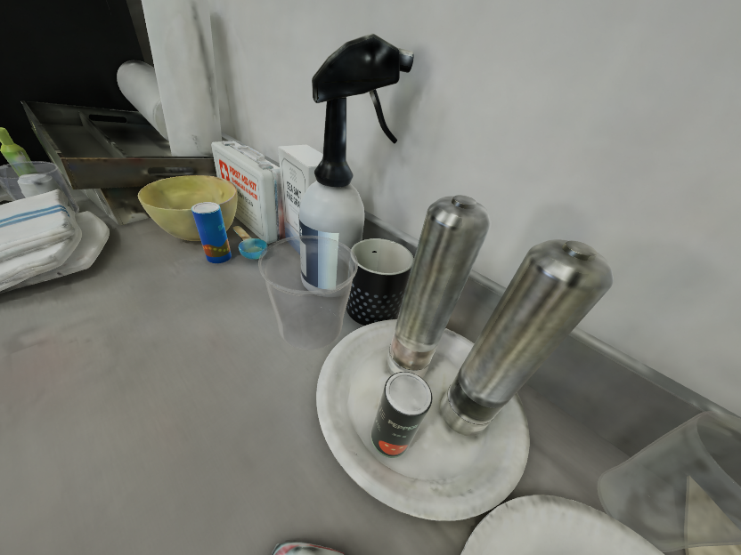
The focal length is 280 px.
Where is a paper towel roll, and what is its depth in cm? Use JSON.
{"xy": [180, 12], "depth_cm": 47.9}
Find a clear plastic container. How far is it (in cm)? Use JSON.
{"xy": [297, 294], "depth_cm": 28.4}
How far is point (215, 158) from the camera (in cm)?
56.4
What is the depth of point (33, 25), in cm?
60.2
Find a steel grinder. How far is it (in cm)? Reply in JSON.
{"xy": [474, 395], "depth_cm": 25.9}
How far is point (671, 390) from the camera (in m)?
0.258
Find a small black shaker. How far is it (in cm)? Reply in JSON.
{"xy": [406, 416], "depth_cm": 21.9}
